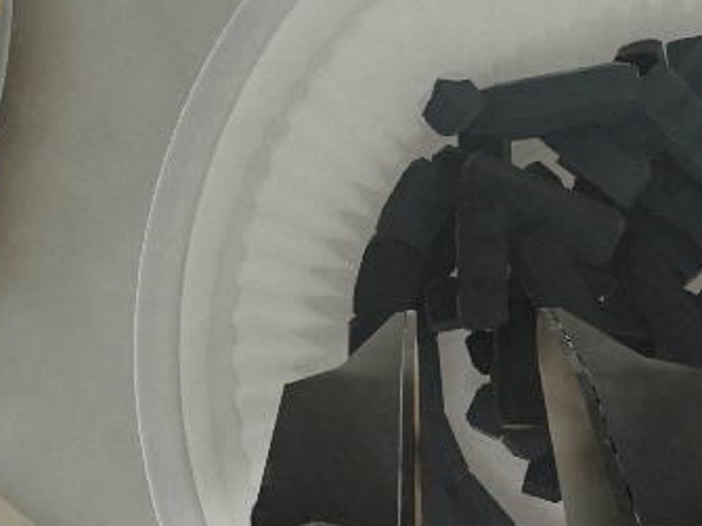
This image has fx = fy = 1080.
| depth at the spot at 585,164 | 6.7 inches |
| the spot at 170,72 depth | 7.6 inches |
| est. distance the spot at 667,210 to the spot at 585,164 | 0.6 inches |
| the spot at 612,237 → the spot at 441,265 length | 1.1 inches |
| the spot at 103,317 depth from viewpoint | 7.5 inches |
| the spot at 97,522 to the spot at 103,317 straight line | 1.4 inches |
